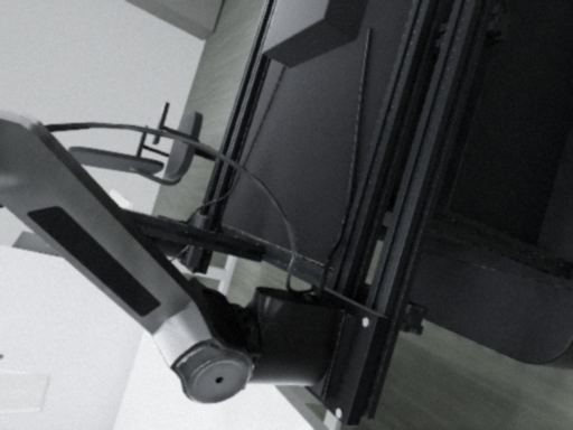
Pixel 433,279 sits 41.5 in from the camera.
Measured from the camera, pixel 1,111 is 9.5 in away.
Seen from the camera, pixel 484,132 lies at a depth of 27.1 in.
Looking through the camera, pixel 471,127 is about 26.5 in away.
From where the picture was taken, pixel 135,420 is about 41.4 in away.
The distance from the camera to pixel 339,78 comes out to 26.1 in.
The range from the camera to pixel 556,91 is 30.4 in.
